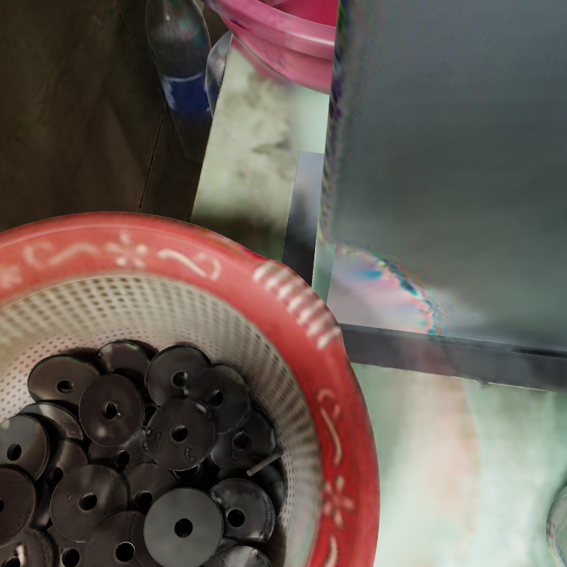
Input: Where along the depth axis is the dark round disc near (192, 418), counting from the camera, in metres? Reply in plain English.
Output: The z-distance from the camera to the dark round disc near (192, 418) is 0.243 m.
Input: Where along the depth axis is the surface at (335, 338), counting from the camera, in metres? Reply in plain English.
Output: The z-distance from the camera to the surface at (335, 338) is 0.186 m.
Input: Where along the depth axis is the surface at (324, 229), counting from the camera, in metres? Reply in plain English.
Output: The z-distance from the camera to the surface at (324, 229) is 0.198 m.
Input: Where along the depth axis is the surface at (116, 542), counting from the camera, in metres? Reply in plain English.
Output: The z-distance from the camera to the surface at (116, 542) is 0.214 m.
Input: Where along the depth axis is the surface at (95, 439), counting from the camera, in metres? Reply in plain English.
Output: The z-distance from the camera to the surface at (95, 439) is 0.240 m.
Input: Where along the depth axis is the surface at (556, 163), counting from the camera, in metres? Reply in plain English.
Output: The z-distance from the camera to the surface at (556, 163) is 0.146 m.
